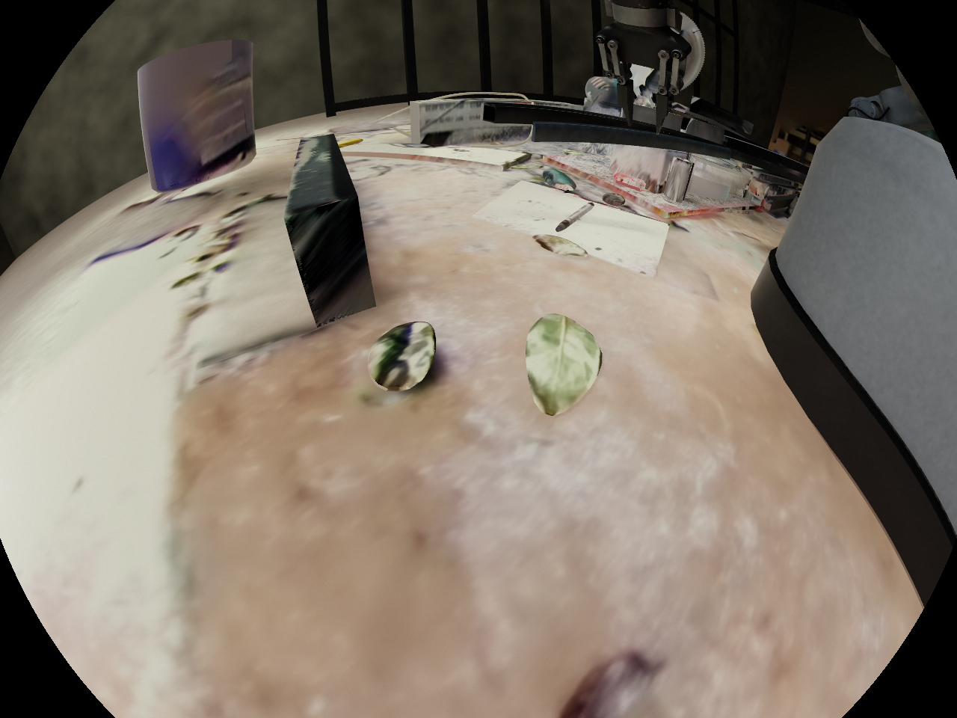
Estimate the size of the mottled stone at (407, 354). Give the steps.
True span: about 4.9 cm
Opposite edges: (367, 367), (435, 347)
Span in pixels = sqrt((435 - 367)^2 + (367 - 347)^2) = 71 px
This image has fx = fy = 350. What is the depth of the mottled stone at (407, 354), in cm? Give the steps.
Distance from the camera = focal length * true span / span in pixels = 350 * 4.9 / 71 = 24.2 cm
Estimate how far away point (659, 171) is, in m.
0.508
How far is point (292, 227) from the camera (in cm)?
20.7
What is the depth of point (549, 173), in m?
0.535
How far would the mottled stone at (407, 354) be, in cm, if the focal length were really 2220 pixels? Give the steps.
Distance from the camera = focal length * true span / span in pixels = 2220 * 4.9 / 71 = 153.2 cm
